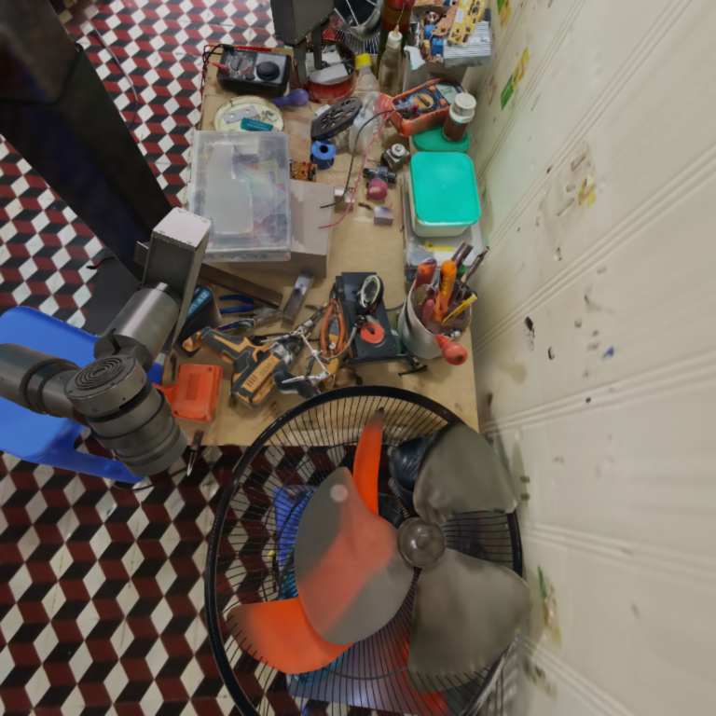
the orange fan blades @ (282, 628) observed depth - 51.1 cm
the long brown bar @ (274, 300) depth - 73.2 cm
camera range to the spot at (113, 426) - 31.3 cm
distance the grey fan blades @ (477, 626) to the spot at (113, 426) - 56.7 cm
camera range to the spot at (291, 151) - 83.2 cm
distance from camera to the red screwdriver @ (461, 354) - 54.7 cm
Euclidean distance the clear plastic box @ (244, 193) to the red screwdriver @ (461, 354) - 44.8 cm
